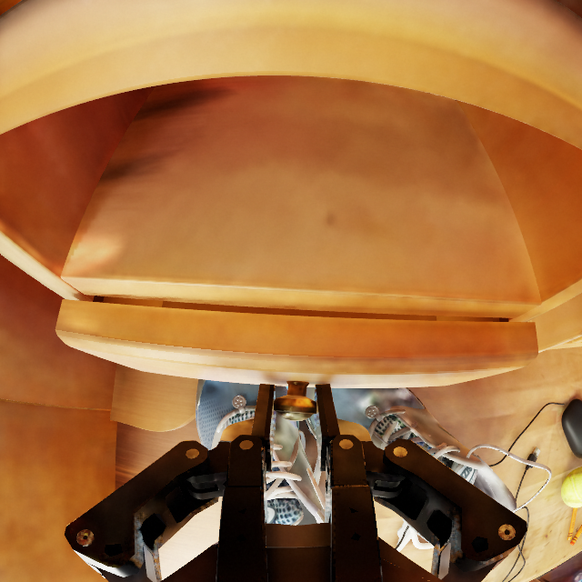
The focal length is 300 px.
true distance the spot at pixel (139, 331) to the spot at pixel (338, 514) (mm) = 89
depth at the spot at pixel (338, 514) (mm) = 63
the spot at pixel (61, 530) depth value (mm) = 154
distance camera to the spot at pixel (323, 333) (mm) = 100
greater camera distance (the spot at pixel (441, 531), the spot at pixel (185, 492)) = spot at pixel (185, 492)
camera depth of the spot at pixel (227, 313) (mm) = 102
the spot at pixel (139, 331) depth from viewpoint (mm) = 99
